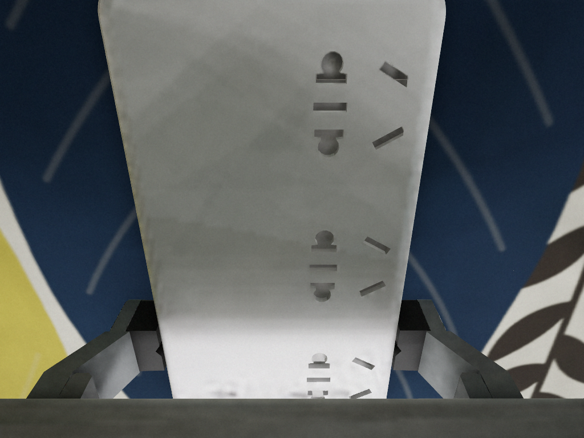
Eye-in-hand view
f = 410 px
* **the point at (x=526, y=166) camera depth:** 0.145 metres
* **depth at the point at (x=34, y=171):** 0.146 metres
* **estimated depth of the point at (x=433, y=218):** 0.155 metres
